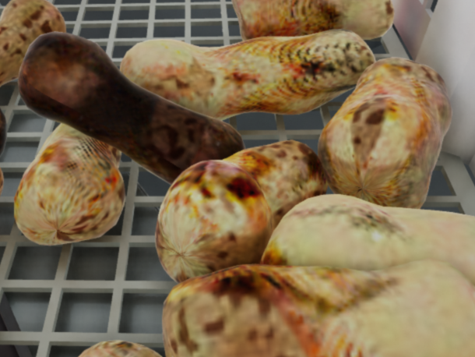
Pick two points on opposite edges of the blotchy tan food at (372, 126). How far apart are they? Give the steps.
Physical span ≈ 3.2 cm
Endpoints: (335, 114), (440, 149)
Apparent span = √((440 − 335)² + (149 − 114)²) = 111 px
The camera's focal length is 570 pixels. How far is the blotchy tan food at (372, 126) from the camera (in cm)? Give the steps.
Depth = focal length × physical span / apparent span = 570 × 3.2 / 111 = 16.4 cm
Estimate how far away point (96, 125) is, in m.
0.166
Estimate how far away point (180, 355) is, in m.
0.114
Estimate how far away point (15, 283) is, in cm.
16.5
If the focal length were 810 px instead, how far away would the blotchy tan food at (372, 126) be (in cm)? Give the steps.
Depth = focal length × physical span / apparent span = 810 × 3.2 / 111 = 23.4 cm
